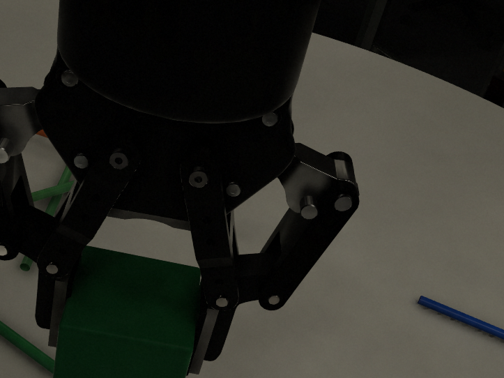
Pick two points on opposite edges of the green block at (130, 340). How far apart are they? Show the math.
Real size ~ 4.9 cm
Opposite edges: (58, 326), (192, 352)
Size in the image = sqrt((192 - 58)**2 + (352 - 326)**2) = 136 px
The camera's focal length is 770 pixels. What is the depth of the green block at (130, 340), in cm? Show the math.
Distance from the camera = focal length * real size / size in the image = 770 * 4.9 / 136 = 27.7 cm
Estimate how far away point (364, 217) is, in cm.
73.2
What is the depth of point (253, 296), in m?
0.288
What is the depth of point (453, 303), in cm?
65.7
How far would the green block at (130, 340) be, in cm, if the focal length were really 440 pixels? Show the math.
Distance from the camera = focal length * real size / size in the image = 440 * 4.9 / 136 = 15.9 cm
